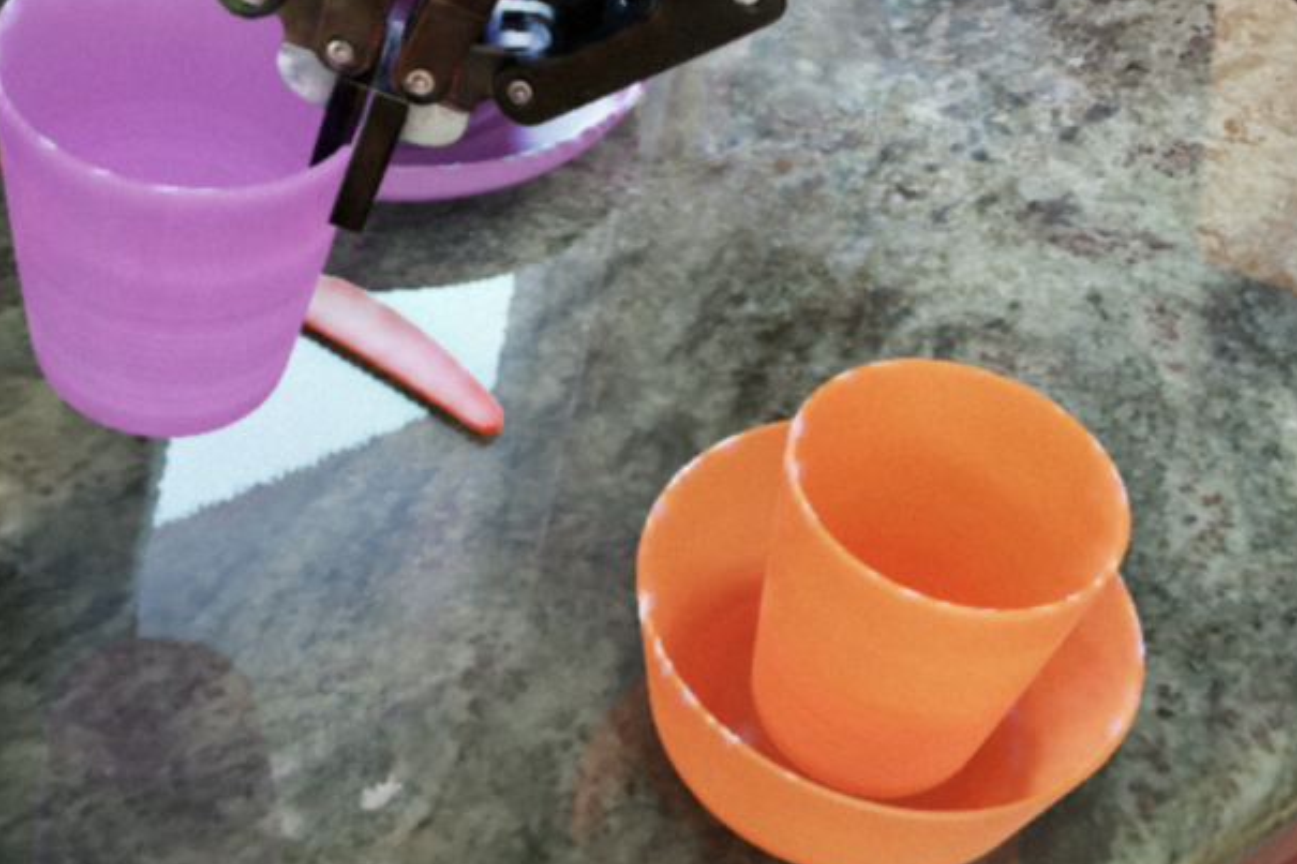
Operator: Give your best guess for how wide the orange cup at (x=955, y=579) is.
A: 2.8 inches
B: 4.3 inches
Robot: A: 2.8 inches
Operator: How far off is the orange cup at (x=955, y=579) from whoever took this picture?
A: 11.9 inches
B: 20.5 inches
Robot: B: 20.5 inches
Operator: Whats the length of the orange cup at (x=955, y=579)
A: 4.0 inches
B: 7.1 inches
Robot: A: 4.0 inches
